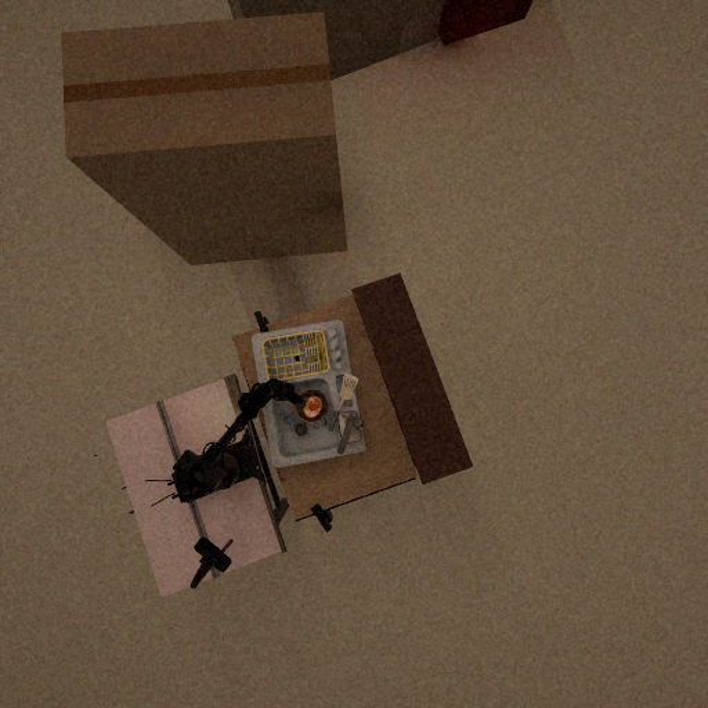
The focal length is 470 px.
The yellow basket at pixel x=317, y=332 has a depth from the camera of 138 cm.
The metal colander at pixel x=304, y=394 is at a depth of 140 cm.
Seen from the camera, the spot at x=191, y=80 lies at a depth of 128 cm.
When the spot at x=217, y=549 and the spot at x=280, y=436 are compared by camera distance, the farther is the spot at x=280, y=436.
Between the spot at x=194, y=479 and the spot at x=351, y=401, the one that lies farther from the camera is the spot at x=351, y=401.
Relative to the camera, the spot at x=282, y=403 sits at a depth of 141 cm.
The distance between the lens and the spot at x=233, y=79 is 128 cm.
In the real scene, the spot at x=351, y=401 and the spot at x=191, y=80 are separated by 98 cm, point to point.
